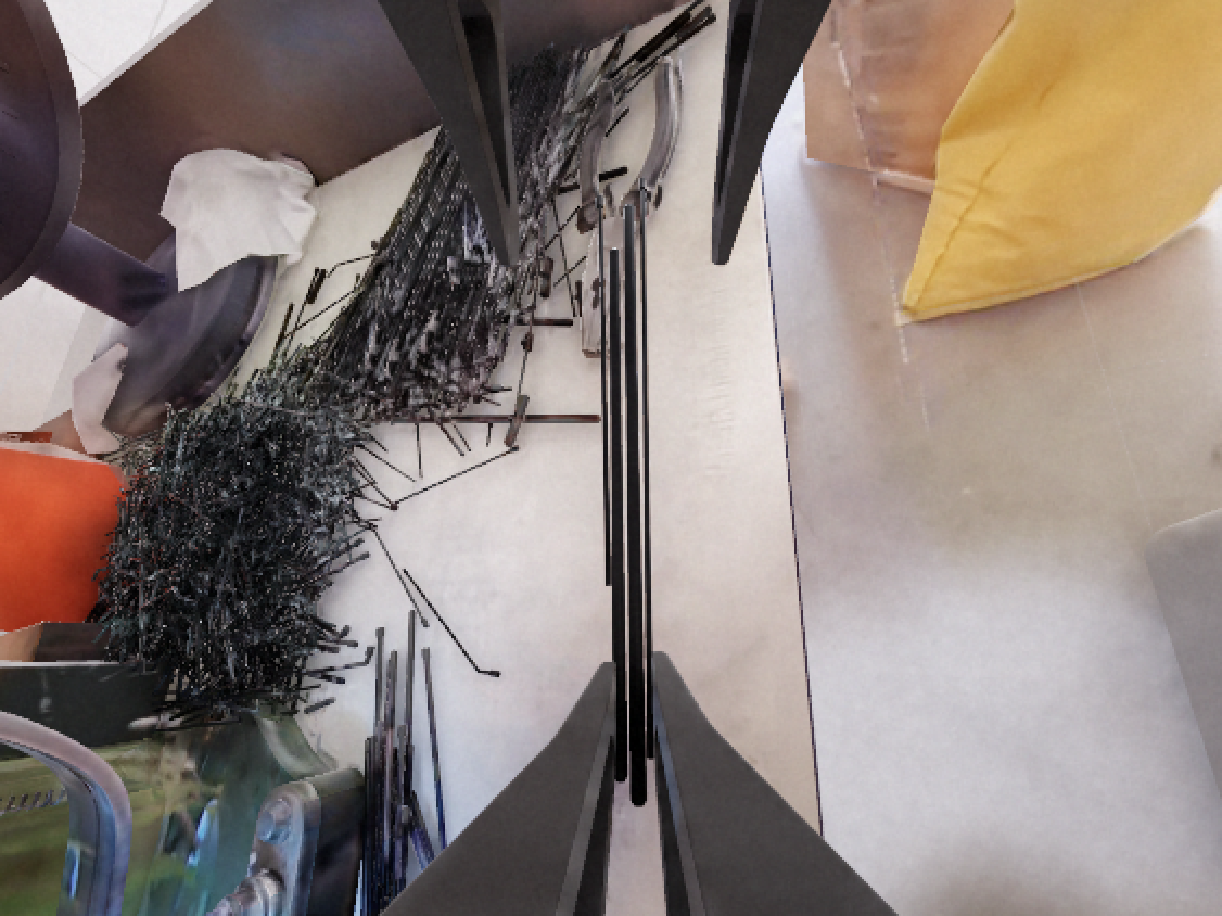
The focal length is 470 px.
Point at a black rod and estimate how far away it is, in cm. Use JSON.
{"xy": [645, 650], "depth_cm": 11.4}
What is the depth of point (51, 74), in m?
0.269
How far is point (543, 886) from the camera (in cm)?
4.8
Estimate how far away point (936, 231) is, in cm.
79.9
